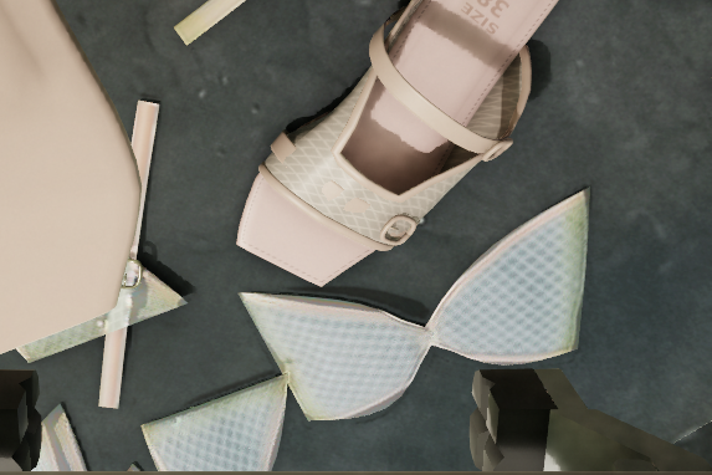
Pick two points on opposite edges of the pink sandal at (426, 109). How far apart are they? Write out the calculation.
Actual span ≈ 8.5 cm
Endpoints: (369, 55), (480, 160)
Apparent span = √((480 − 369)² + (160 − 55)²) = 153 px
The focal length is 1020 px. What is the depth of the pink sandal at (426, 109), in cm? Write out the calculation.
Depth = focal length × actual span / apparent span = 1020 × 8.5 / 153 = 56.7 cm
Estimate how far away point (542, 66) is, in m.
0.583
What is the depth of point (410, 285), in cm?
62.4
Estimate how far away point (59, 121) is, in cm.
23.9
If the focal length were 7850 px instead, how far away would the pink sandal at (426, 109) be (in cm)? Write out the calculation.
Depth = focal length × actual span / apparent span = 7850 × 8.5 / 153 = 436.1 cm
